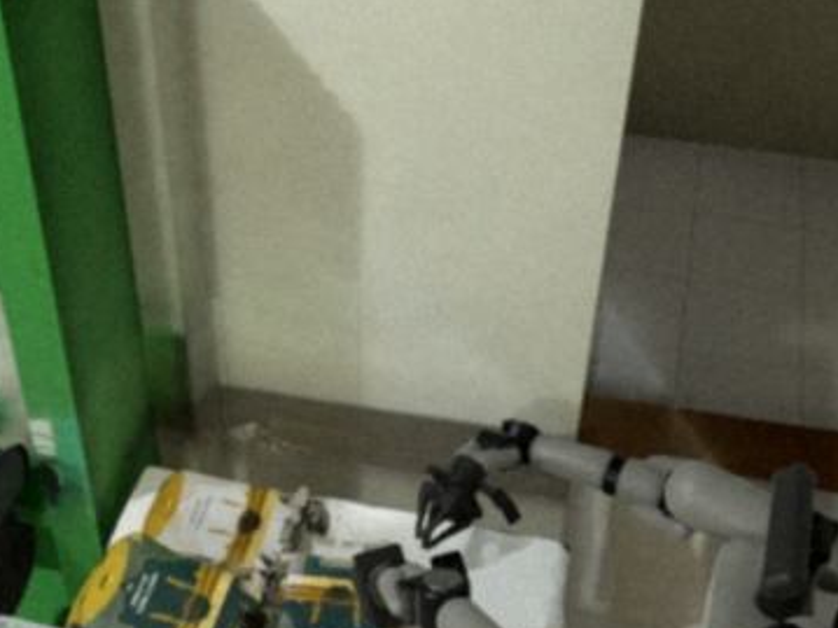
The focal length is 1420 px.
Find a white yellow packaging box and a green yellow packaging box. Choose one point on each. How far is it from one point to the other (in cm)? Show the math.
White yellow packaging box: at (248, 521), depth ~ 217.0 cm
Green yellow packaging box: at (164, 582), depth ~ 199.2 cm
Offset in the image plane ~ 12.7 cm
Depth offset = 217.0 - 199.2 = 17.8 cm
Straight-line distance = sqrt(offset in the image plane**2 + depth offset**2) = sqrt(12.7**2 + 17.8**2) = 21.9 cm
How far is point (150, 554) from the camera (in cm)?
202.2
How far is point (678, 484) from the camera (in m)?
1.80
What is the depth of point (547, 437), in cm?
218.3
